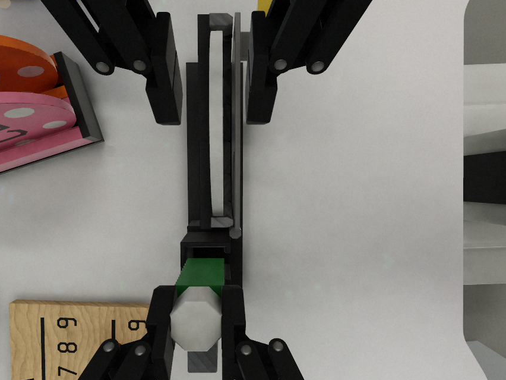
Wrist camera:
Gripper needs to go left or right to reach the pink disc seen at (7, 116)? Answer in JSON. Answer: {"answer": "left"}
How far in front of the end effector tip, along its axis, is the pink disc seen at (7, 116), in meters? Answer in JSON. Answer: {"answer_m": 0.092}
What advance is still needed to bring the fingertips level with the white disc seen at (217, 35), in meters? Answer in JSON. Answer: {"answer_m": 0.094}
